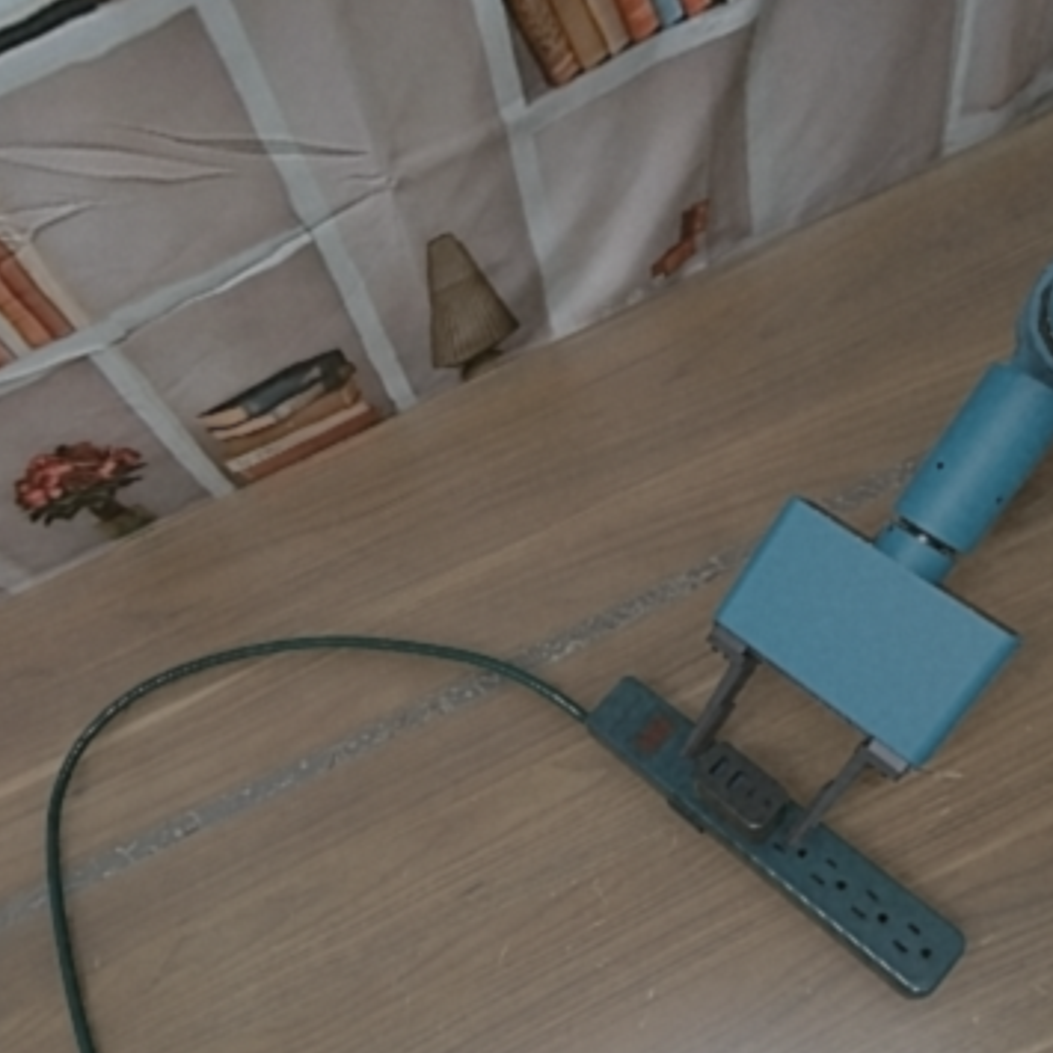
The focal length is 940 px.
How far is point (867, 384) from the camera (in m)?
0.733
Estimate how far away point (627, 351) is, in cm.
79.0
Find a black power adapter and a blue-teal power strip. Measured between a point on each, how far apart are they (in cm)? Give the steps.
Black power adapter: at (760, 802), depth ≈ 53.7 cm
Blue-teal power strip: at (888, 926), depth ≈ 53.7 cm
Difference in the image plane ≈ 10.2 cm
Depth difference = 53.7 - 53.7 = 0.0 cm
Total distance = sqrt(difference in the image plane^2 + depth difference^2) = sqrt(10.2^2 + 0.0^2) = 10.2 cm
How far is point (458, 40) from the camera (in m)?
0.587
